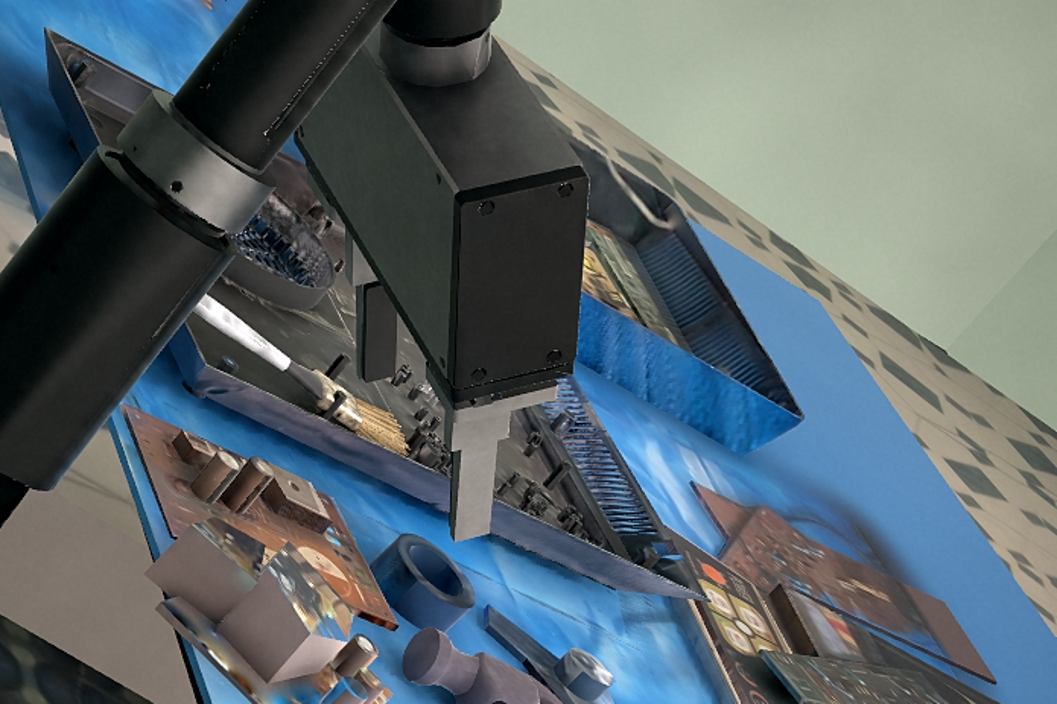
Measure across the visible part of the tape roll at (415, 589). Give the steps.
Physical span ~ 4.9 cm
Edges: (386, 548), (458, 620)
Apparent span = sqrt((458 - 386)**2 + (620 - 548)**2) = 102 px
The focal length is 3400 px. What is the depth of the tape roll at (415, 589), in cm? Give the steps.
Depth = focal length * physical span / apparent span = 3400 * 4.9 / 102 = 163.3 cm
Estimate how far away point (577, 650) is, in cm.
170.2
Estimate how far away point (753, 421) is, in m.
2.187
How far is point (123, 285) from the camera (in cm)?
100.9
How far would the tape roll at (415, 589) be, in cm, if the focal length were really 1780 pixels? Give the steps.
Depth = focal length * physical span / apparent span = 1780 * 4.9 / 102 = 85.5 cm
